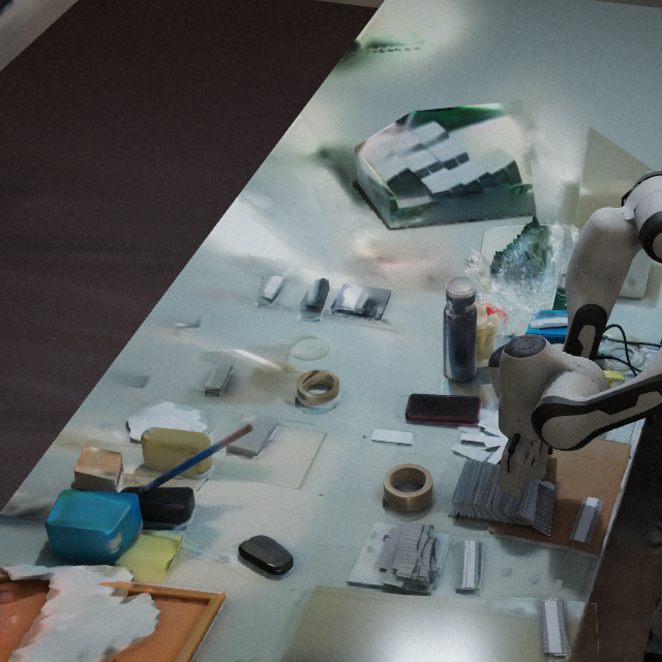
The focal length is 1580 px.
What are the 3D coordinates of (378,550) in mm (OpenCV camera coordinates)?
(92, 430, 3088)

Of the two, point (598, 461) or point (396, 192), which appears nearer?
point (598, 461)

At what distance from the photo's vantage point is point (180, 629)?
2941mm

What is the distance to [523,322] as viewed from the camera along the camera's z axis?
359.2 centimetres

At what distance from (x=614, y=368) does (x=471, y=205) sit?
0.697 meters

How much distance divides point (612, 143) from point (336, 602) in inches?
70.78

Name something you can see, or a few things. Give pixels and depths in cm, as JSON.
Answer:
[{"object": "wooden tray", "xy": [192, 605], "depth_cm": 298.7}, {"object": "black holder", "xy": [154, 509], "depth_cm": 316.0}, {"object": "brown tape roll", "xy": [425, 479], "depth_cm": 320.8}]

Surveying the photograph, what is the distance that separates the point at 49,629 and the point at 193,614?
269mm

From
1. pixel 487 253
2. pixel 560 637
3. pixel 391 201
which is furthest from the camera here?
pixel 391 201

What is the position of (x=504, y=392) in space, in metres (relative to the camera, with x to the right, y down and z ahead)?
(0.292, 0.104, 2.664)

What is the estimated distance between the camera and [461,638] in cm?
288.7

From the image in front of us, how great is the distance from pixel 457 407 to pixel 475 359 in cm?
14.1

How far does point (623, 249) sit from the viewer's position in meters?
2.876

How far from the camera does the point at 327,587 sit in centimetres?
300.4

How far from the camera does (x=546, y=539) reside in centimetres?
309.6

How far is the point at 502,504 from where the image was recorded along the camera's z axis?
314.2 cm

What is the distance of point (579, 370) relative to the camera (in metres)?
2.617

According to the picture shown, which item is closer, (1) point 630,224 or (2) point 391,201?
(1) point 630,224
